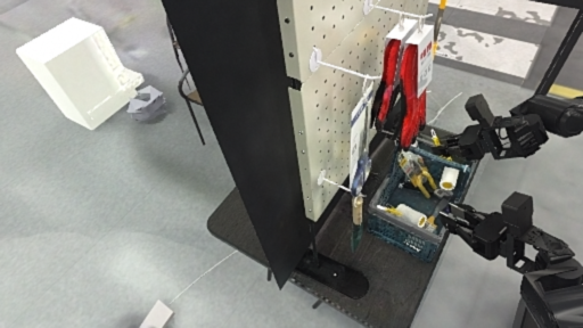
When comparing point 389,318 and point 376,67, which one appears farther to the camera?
point 389,318

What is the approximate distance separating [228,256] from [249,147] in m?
1.413

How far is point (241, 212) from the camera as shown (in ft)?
3.901

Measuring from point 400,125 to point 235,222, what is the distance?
0.653 m

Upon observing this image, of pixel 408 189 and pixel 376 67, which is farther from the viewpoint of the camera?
pixel 408 189

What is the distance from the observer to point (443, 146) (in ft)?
3.204

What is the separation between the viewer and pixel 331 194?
85.6cm

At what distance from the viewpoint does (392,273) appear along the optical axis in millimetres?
1009

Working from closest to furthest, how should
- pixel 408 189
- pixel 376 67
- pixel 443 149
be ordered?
pixel 376 67 → pixel 443 149 → pixel 408 189

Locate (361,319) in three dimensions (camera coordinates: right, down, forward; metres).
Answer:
(0.182, 0.405, 0.943)

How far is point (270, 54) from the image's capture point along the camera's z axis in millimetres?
533

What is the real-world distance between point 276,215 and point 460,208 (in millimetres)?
404

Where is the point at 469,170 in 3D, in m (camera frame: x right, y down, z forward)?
(0.439, 0.015, 0.891)

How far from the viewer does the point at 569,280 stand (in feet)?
1.938

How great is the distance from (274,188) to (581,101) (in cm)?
71.1

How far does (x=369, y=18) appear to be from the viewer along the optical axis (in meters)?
0.647

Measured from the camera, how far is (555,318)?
55.0 centimetres
